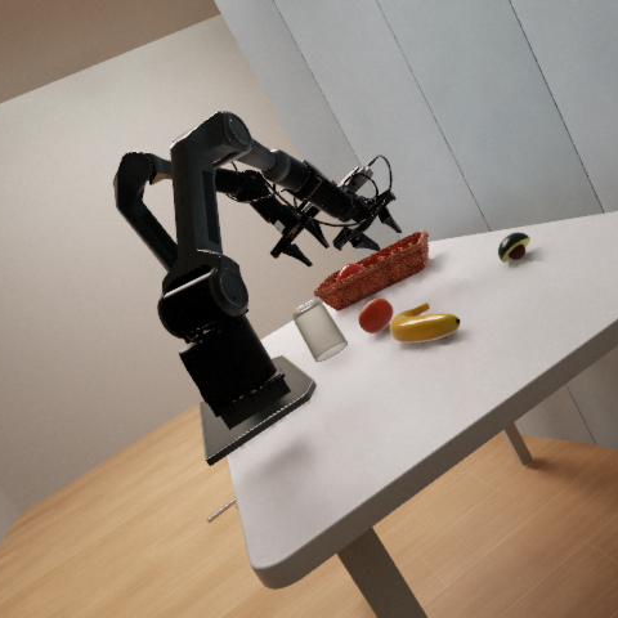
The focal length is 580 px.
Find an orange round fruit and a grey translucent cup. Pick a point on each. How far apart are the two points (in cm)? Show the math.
Orange round fruit: at (374, 322), depth: about 98.2 cm
Grey translucent cup: at (330, 344), depth: about 102.3 cm
Offset in the image plane: about 8.7 cm
Depth offset = 102.3 - 98.2 = 4.1 cm
Distance = sqrt(offset in the image plane^2 + depth offset^2) = sqrt(8.7^2 + 4.1^2) = 9.6 cm
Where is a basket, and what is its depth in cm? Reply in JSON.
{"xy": [416, 247], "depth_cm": 129.8}
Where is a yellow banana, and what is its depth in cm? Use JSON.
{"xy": [411, 332], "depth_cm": 82.1}
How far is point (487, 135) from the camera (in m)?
1.39
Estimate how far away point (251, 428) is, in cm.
83.3
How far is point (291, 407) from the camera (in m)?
0.85
